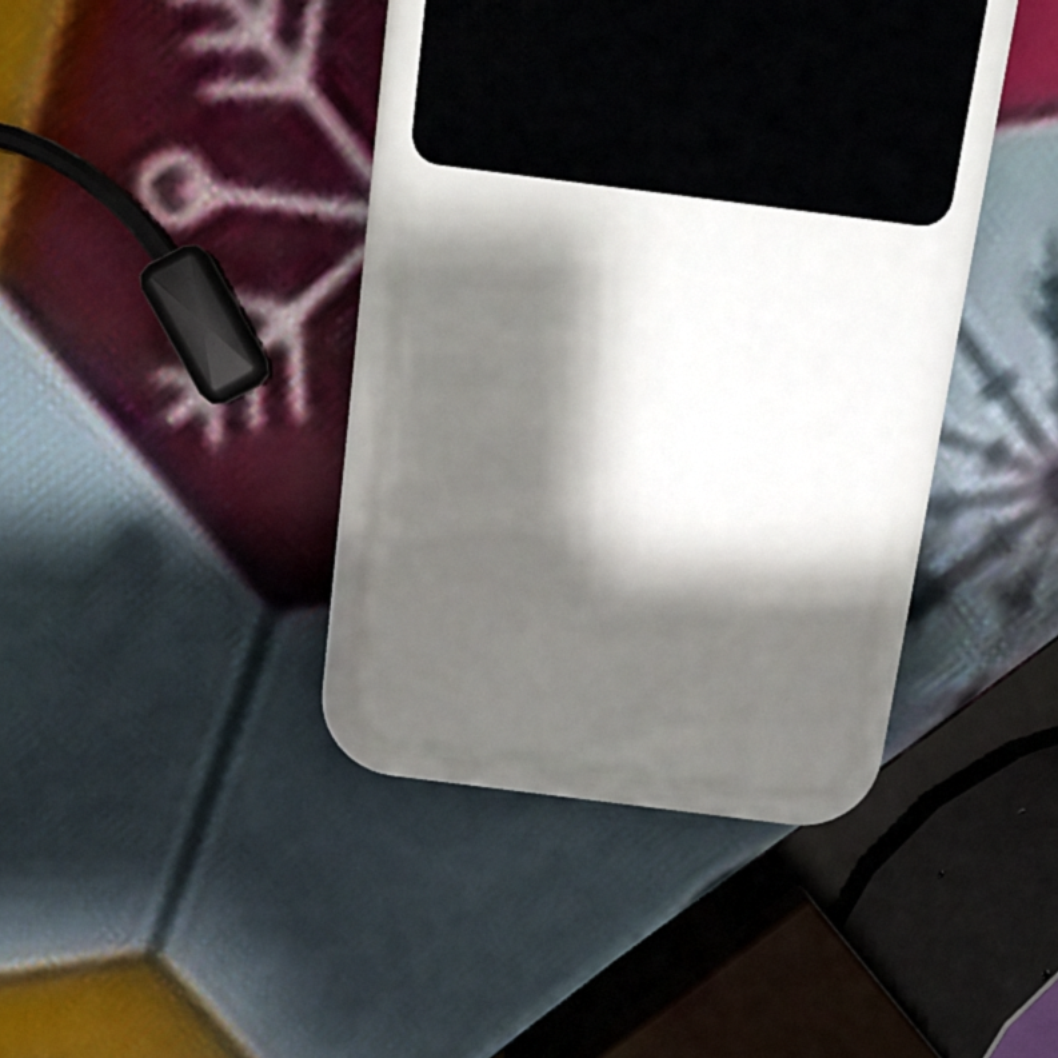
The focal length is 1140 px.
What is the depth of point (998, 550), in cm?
16.0
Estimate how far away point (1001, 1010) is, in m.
0.64
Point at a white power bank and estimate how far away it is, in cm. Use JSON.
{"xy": [557, 613], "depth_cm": 13.1}
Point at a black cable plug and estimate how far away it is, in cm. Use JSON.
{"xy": [220, 379], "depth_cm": 15.1}
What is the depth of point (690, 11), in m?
0.12
